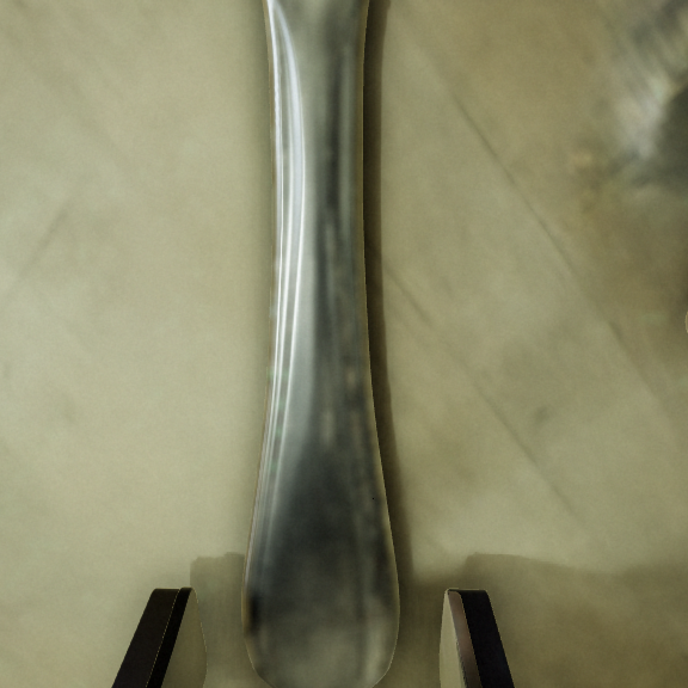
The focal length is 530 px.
Operator: What's the left-right, up-down, front-back correction to get the jaws on the spot at pixel column 292, row 20? I need it in centimetres.
Robot: 0.3 centimeters left; 9.4 centimeters up; 1.4 centimeters forward
Operator: What advance is still needed to bring the fingertips level with the spot at pixel column 318, row 28? I need it in centimetres.
Robot: about 1.4 centimeters
Operator: Along the gripper's forward direction, how far do the fingertips have left to the spot at pixel column 301, row 83? I need it in centimetres.
Robot: about 1.3 centimeters
Operator: Move the jaws to point at the spot at pixel column 301, row 83: how far each way? I need it in centimetres.
Robot: 0.2 centimeters left; 8.7 centimeters up
Operator: In the wrist camera's image, what's the vertical gap between the spot at pixel column 318, row 28 and the gripper's pointing direction? I need it in centimetres.
Robot: 9.4 centimeters up
